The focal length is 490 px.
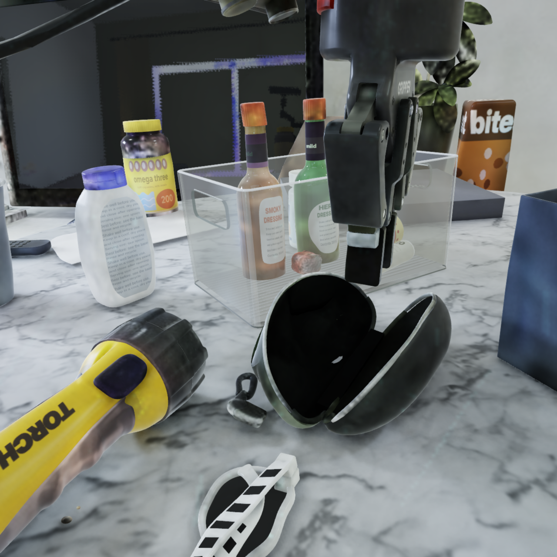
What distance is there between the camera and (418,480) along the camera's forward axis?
26.3 centimetres

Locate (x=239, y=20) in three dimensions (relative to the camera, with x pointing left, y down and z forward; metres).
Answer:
(0.095, -0.631, 1.208)

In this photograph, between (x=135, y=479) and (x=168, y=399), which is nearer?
(x=135, y=479)

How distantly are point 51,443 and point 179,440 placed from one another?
0.276 feet

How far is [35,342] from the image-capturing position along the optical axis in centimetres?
43.9

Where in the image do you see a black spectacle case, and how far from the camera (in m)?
[313,313], 0.407 m

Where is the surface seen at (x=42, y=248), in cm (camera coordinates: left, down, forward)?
(32.4, -4.1, 67.8)

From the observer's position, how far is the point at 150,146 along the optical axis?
79.5cm

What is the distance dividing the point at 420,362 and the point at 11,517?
21.6 centimetres

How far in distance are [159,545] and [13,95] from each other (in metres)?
1.529

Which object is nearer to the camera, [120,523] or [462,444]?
[120,523]

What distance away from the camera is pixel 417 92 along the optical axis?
1.039 m

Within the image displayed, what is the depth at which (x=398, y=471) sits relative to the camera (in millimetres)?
271

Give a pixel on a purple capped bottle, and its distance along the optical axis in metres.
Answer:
(122,219), 0.476 metres

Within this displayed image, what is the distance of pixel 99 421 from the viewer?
0.262m

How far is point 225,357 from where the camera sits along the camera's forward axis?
1.298 ft

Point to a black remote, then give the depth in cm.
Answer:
(34,247), 67.2 cm

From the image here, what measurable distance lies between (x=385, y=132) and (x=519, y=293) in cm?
17.0

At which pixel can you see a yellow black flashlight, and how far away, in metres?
(112, 401), 0.270 metres

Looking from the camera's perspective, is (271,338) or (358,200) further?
(271,338)

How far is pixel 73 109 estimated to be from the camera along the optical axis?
4.546 feet
